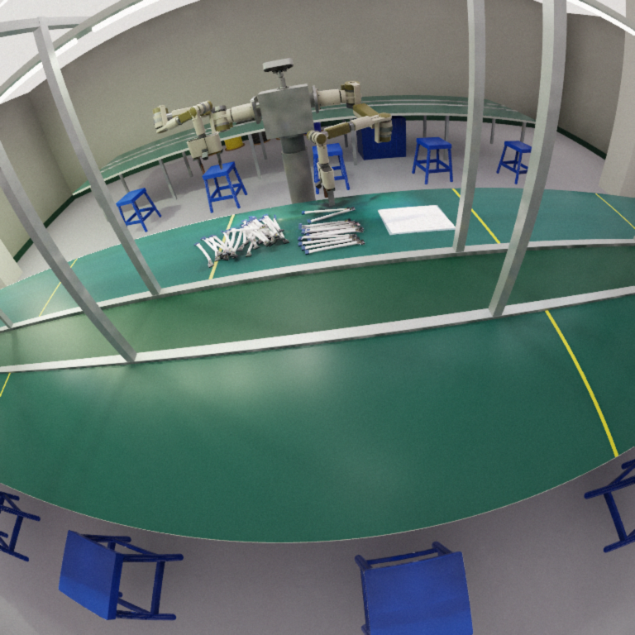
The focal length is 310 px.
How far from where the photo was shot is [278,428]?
762mm

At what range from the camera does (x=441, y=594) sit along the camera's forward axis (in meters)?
0.595

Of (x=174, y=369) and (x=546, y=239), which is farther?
(x=546, y=239)

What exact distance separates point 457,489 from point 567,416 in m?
0.389

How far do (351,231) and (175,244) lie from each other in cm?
89.9

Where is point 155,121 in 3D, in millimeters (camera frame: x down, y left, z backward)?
(-1011, 836, -1238)

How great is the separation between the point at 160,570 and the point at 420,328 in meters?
1.465

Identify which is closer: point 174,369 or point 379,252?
point 174,369

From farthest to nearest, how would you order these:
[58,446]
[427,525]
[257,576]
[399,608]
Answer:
[257,576], [58,446], [399,608], [427,525]

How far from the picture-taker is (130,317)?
45.39 inches

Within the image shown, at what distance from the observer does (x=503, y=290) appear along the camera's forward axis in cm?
80.1

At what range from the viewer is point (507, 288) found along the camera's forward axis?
79.7cm

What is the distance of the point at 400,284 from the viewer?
106.4 centimetres

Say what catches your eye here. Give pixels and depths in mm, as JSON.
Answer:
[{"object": "white paper sheets", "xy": [404, 216], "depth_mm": 1338}]

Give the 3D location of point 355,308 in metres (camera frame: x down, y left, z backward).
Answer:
(-0.028, -0.126, -1.013)

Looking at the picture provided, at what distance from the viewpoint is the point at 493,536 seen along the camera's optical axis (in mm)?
990

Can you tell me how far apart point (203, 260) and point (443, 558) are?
145.8cm

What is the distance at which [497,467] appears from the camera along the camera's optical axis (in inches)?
23.64
